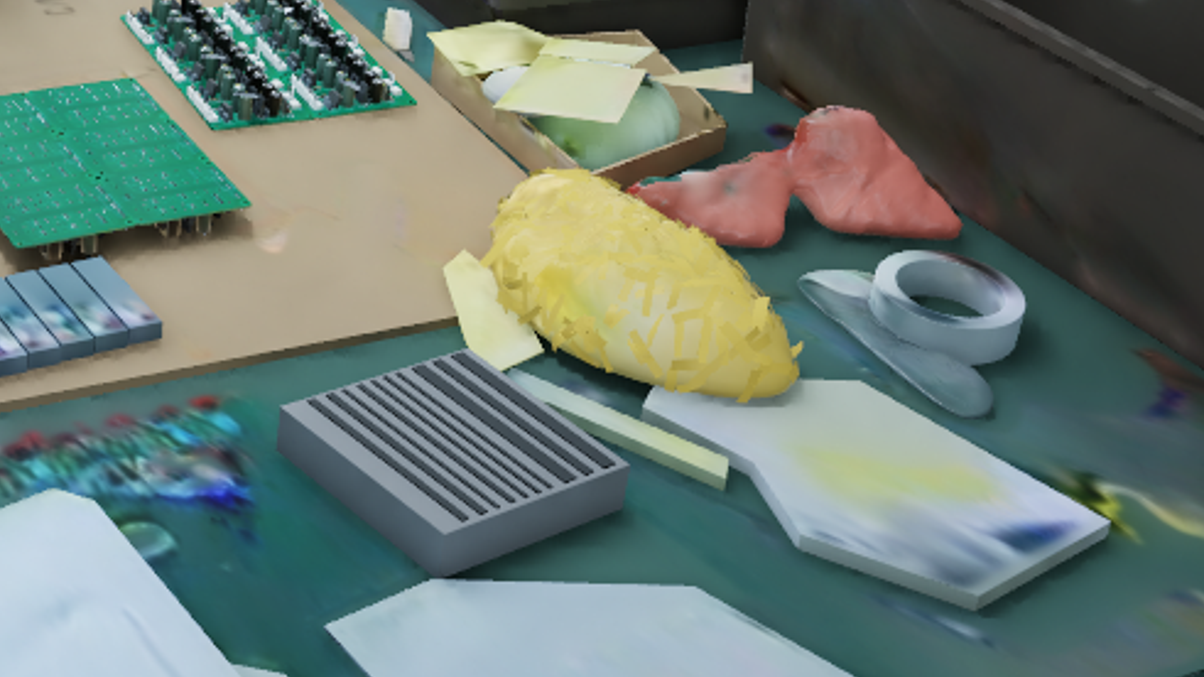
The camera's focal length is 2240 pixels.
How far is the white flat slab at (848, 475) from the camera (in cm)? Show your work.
True size: about 23.4 cm
Edge pixels: (705, 395), (1032, 578)
Size in pixels = sqrt((1032 - 705)^2 + (578 - 395)^2) = 375 px
Depth = focal length * true size / size in pixels = 2240 * 23.4 / 375 = 139.8 cm
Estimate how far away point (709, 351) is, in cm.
143.6
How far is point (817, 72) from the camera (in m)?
1.834
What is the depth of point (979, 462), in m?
1.410
